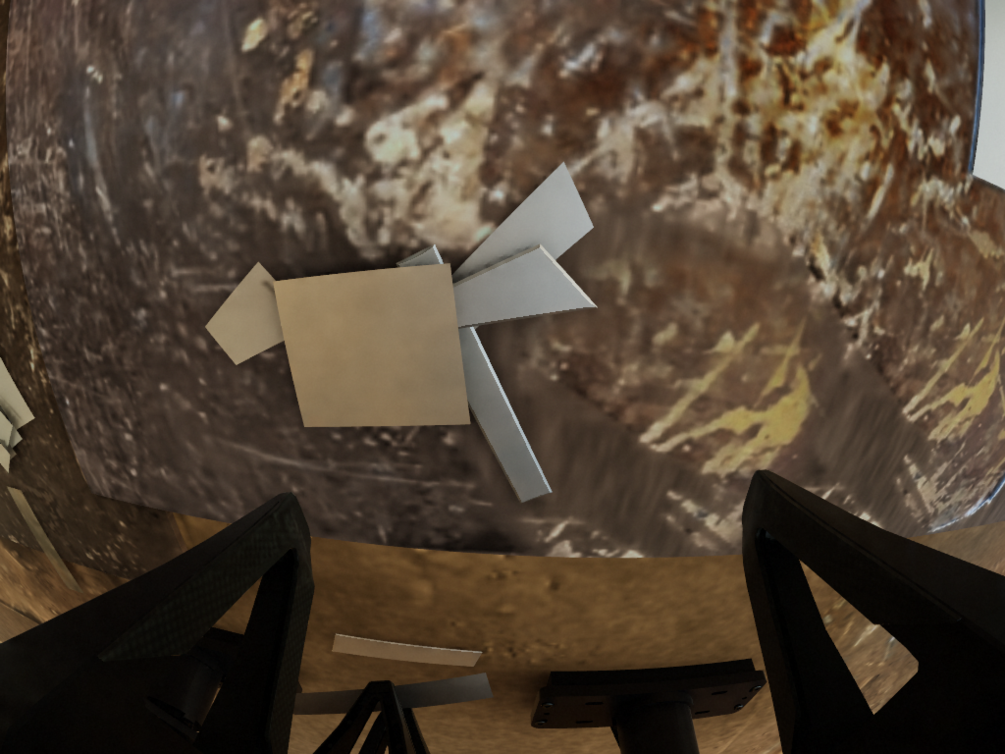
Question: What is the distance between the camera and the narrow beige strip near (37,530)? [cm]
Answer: 29.5 cm.

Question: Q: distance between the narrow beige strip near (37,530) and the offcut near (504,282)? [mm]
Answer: 449 mm.

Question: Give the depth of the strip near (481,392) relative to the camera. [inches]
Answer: 8.5 in.

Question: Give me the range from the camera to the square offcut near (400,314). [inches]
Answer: 7.7 in.

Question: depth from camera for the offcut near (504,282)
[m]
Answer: 0.191 m.

